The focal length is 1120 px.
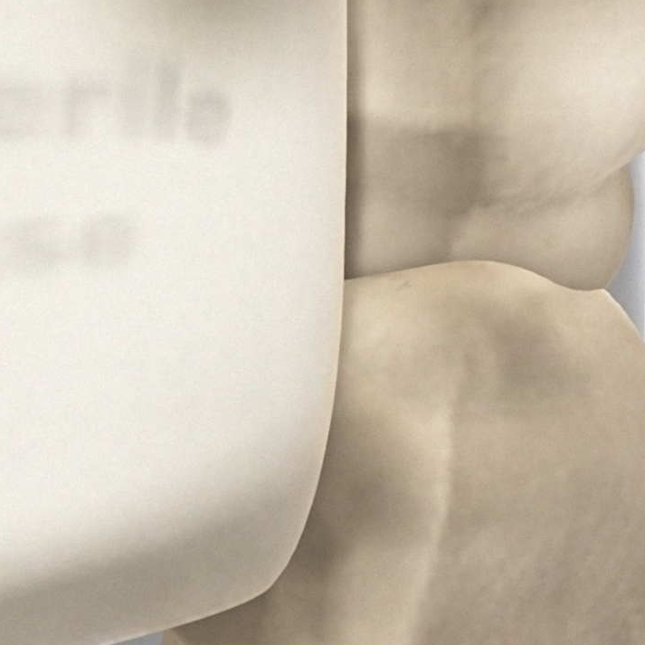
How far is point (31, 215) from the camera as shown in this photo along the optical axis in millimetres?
70

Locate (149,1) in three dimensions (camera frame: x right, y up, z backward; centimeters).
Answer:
(-1.0, 1.9, -6.8)

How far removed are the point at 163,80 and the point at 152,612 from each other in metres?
0.047

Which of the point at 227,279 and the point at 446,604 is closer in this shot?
the point at 227,279

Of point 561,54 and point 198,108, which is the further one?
point 561,54

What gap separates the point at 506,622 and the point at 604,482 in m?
0.019

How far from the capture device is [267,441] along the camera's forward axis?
0.300ft

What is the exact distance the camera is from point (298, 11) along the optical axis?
0.077 metres

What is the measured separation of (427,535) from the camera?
113mm

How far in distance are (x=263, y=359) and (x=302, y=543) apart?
0.106 feet

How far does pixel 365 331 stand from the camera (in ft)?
0.390

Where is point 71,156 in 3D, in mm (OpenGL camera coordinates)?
(-15, 10, -69)

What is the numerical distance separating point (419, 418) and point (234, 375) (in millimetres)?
34

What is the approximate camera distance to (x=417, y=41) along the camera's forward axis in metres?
0.108

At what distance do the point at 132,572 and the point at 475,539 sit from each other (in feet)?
0.133

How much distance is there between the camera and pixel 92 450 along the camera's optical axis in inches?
3.11

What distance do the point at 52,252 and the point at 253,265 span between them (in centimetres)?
1.6

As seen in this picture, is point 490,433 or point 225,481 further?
point 490,433

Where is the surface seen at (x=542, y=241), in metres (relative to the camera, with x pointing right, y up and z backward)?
(0.025, 0.009, -0.126)

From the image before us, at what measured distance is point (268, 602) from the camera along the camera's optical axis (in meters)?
0.122

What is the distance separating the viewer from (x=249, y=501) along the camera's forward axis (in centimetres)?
9.3
